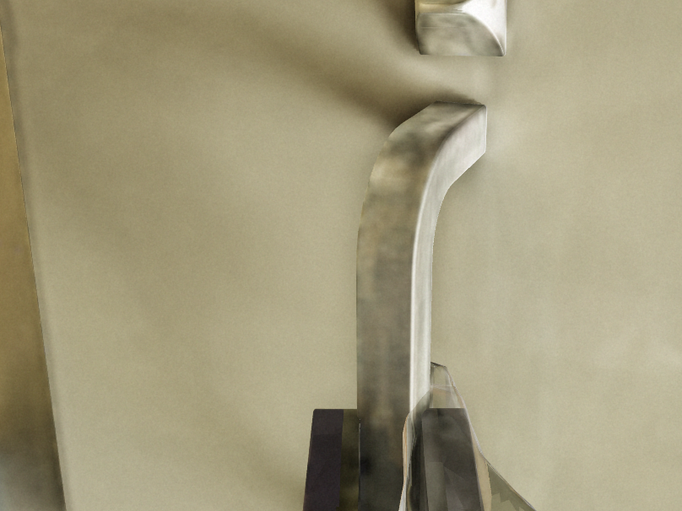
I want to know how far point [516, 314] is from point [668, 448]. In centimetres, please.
3.2 cm
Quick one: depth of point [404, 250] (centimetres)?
12.4 cm
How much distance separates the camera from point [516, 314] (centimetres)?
15.4 cm
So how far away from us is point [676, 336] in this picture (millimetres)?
143 mm
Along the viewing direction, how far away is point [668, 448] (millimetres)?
150 mm
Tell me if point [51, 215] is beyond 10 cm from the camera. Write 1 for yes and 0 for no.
1
